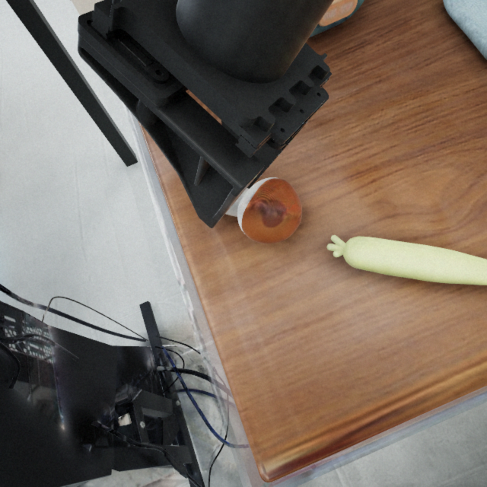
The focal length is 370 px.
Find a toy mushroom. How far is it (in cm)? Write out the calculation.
Position in the image: (266, 205)
Endpoints: (245, 234), (293, 187)
Size in pixels = √((293 - 245)² + (234 - 187)²) = 67 px
True size ≈ 4.2 cm
Depth = focal length · true size / size in pixels = 370 · 4.2 / 67 = 23.2 cm
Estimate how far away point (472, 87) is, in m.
0.287
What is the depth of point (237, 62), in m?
0.154
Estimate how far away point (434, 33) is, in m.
0.319
